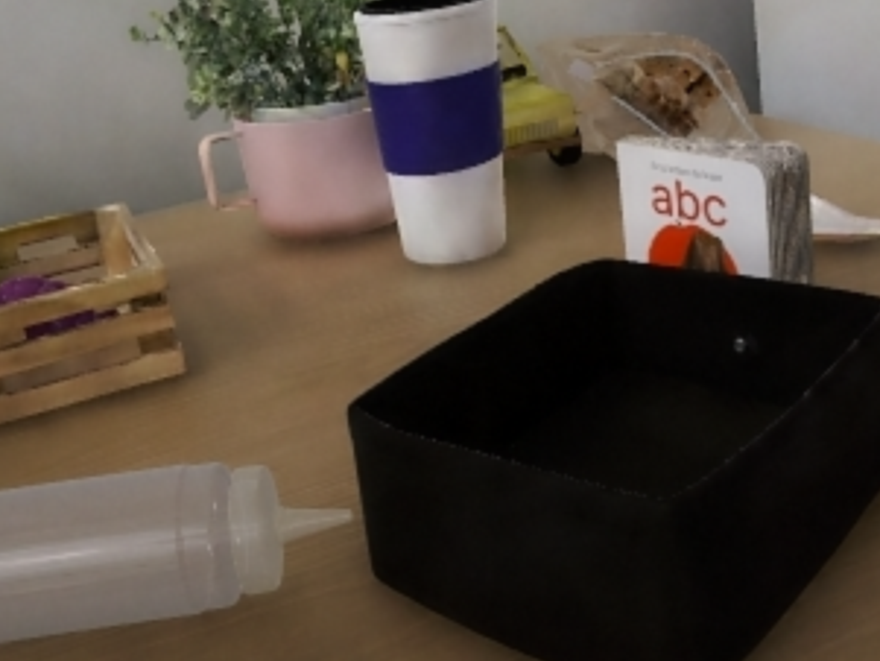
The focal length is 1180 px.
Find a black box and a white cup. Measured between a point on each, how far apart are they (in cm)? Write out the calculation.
Black box: at (589, 542), depth ≈ 34.5 cm
White cup: at (448, 48), depth ≈ 69.4 cm
Offset across the image ≈ 18.5 cm
Depth offset = 69.4 − 34.5 = 34.9 cm
Total distance = √(offset across the image² + depth offset²) = √(18.5² + 34.9²) = 39.5 cm
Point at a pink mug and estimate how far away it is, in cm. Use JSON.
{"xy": [293, 179], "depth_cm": 79.8}
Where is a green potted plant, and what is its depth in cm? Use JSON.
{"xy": [247, 4], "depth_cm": 79.8}
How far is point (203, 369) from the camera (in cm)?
62.8
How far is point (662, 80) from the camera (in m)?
0.884
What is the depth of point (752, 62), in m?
1.221
